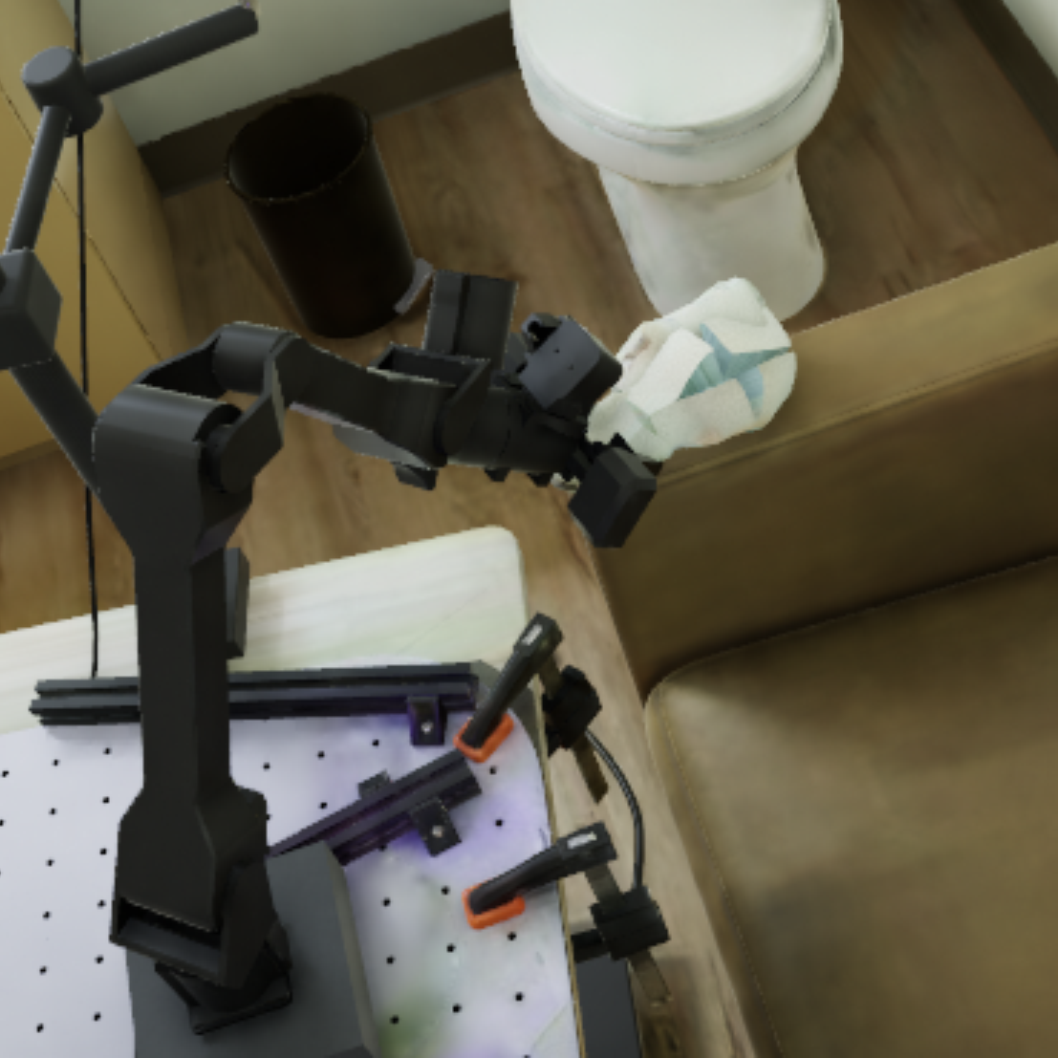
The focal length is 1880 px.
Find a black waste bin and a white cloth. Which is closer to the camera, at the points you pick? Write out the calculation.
Black waste bin: pixel (291, 193), depth ≈ 261.4 cm
White cloth: pixel (672, 394), depth ≈ 136.9 cm
Depths: 136.9 < 261.4
Closer: white cloth
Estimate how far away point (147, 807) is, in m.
1.066
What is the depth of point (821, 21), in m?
2.060
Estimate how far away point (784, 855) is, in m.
1.460
